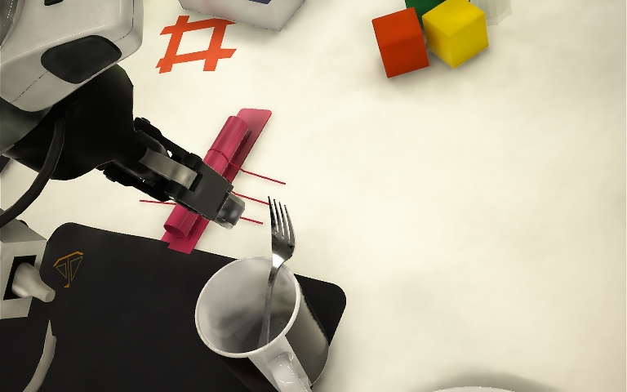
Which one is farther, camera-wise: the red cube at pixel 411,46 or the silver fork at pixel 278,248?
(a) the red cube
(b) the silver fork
(a) the red cube
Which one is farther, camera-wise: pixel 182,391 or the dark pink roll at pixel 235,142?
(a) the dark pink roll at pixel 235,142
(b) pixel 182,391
(a) the dark pink roll at pixel 235,142
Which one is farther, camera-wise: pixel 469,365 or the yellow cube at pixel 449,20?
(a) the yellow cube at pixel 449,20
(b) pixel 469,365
(a) the yellow cube at pixel 449,20
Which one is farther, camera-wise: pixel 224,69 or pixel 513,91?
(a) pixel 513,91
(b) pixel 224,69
(b) pixel 224,69
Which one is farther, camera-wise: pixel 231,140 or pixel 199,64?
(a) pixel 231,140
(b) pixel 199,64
(b) pixel 199,64
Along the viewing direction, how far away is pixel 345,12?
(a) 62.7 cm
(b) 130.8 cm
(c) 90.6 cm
(c) 90.6 cm
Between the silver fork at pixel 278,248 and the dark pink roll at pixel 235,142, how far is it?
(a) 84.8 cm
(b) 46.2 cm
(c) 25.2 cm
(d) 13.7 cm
(c) 25.2 cm
